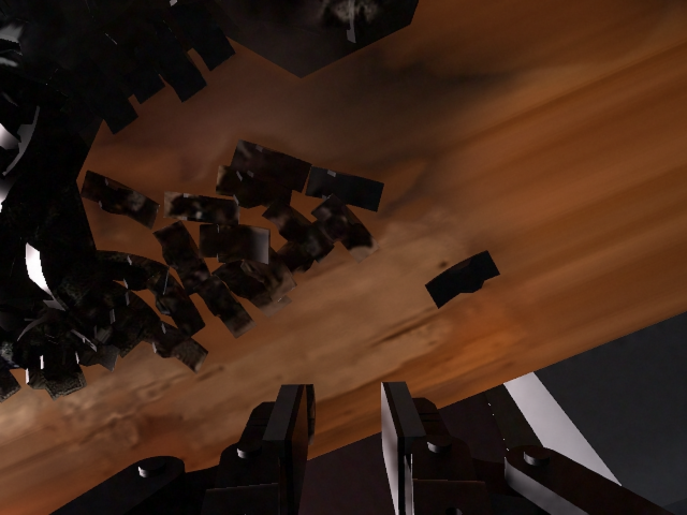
Operator: Is the arm lined up on the dark flat scrap at (171, 341), give or take 50 millimeters? Answer yes or no.
Robot: No
Operator: How should I move — left/right, up/down — so the gripper aims at point (228, 265), in millimeters?
Robot: 48 to the left / 34 up
Operator: With respect to the gripper, is point (292, 173) located on the left or on the right?
Robot: left
Operator: Shift the hand to face point (4, 336): how much over and up or down, in millimeters?
Robot: 141 to the left / 4 up
Operator: Would the gripper still be short of the dark flat scrap at (171, 341) after advancing 37 millimeters in the direction it points? Answer yes or no.
Robot: Yes
Operator: Looking at the wrist camera feed, what's the up/down separation between point (292, 173) and the gripper's pointing line, in millimeters?
Robot: 71 up
